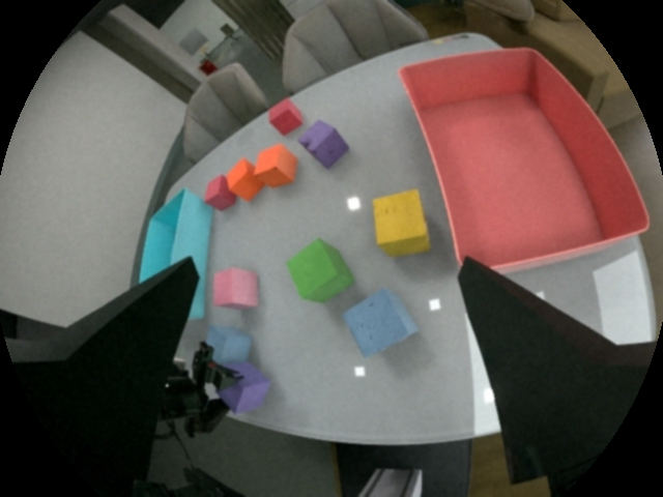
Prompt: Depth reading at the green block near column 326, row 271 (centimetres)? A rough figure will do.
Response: 29 centimeters

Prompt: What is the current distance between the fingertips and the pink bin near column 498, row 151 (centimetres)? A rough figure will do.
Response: 36 centimeters

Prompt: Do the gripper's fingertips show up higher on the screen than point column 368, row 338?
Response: yes

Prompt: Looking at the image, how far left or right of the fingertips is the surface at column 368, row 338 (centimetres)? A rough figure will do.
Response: 4 centimeters right

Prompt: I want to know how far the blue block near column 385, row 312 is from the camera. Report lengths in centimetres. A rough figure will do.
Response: 24 centimeters

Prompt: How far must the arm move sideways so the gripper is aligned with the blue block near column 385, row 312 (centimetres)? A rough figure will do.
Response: 6 centimeters right

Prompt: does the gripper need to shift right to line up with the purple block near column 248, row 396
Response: no

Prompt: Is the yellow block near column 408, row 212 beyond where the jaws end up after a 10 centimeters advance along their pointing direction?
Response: yes

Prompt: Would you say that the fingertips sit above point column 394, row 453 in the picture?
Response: yes

